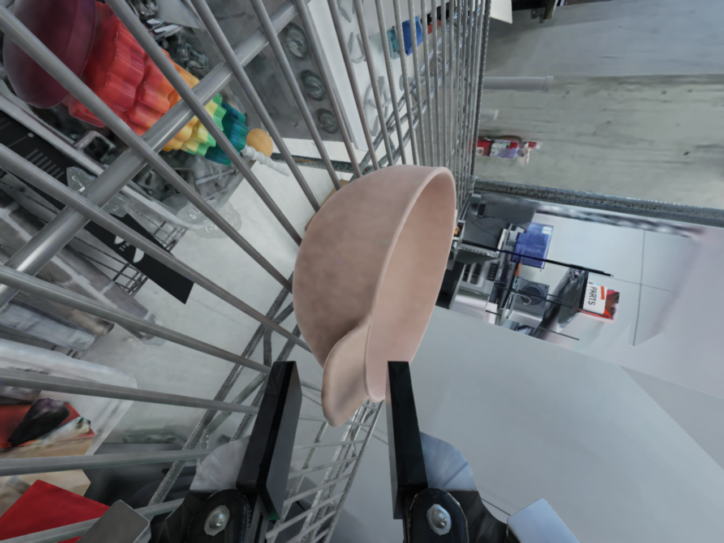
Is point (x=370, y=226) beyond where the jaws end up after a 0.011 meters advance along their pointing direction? yep
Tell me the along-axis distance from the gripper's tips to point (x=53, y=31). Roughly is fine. 0.30 meters forward.
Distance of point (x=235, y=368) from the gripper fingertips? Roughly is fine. 0.09 meters, roughly.
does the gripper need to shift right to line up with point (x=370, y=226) yep
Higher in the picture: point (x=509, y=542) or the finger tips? The finger tips are higher in the picture.
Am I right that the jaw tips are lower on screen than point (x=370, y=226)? Yep.
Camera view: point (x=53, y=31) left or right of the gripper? Hmm, left.
